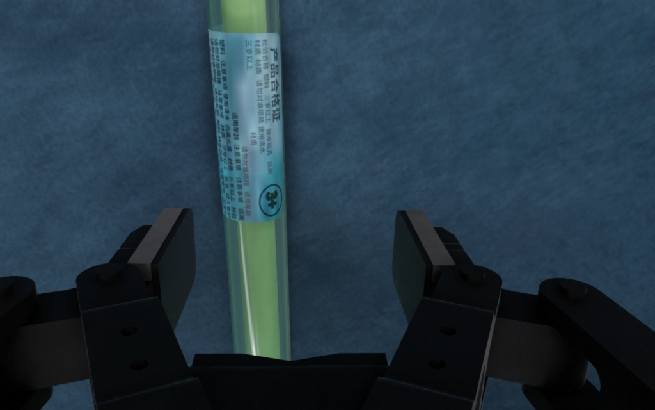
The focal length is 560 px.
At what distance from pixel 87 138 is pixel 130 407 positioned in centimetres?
21.9

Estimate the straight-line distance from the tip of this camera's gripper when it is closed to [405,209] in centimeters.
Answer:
12.9

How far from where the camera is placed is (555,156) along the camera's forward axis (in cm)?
26.7

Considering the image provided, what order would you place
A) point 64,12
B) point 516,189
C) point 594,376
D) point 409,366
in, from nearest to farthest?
1. point 409,366
2. point 64,12
3. point 516,189
4. point 594,376

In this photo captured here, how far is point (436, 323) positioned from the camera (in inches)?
3.50

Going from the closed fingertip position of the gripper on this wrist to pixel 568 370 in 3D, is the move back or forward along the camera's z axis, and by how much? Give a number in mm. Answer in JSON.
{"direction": "back", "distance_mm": 47}

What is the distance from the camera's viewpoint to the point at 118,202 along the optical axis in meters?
0.271

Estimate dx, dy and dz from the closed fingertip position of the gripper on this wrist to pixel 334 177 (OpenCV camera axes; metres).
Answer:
(0.013, -0.024, 0.112)

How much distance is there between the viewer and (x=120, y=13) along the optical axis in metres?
0.238

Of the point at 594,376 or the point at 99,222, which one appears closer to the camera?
the point at 99,222

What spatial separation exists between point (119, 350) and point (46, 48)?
20.7 cm

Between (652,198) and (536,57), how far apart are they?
0.096 m

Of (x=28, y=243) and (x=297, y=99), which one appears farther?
(x=28, y=243)

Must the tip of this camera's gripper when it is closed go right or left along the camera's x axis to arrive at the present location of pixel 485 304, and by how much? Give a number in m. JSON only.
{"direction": "right", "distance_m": 0.038}

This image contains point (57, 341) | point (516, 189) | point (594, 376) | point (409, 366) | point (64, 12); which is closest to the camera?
point (409, 366)

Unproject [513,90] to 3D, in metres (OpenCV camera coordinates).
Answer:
(0.084, -0.052, 0.255)

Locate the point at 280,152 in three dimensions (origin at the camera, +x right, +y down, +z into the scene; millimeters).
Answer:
(-20, -23, 241)

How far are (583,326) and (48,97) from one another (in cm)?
23.8

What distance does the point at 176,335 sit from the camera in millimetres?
302

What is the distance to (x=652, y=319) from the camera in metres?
0.304

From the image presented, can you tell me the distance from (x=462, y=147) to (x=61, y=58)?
0.184 meters

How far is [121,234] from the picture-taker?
0.912 ft

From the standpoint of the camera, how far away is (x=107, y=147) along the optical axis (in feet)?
0.855

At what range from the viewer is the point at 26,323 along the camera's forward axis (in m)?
0.104

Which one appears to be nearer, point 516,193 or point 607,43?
point 607,43

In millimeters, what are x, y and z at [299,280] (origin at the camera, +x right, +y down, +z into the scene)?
(-15, 39, 290)

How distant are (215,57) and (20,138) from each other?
0.106 metres
